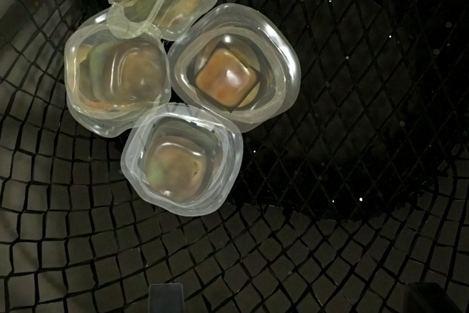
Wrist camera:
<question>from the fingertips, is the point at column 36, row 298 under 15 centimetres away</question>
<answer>Yes</answer>
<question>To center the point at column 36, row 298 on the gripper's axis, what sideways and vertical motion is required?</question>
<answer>Left: 6.8 centimetres; down: 2.3 centimetres</answer>
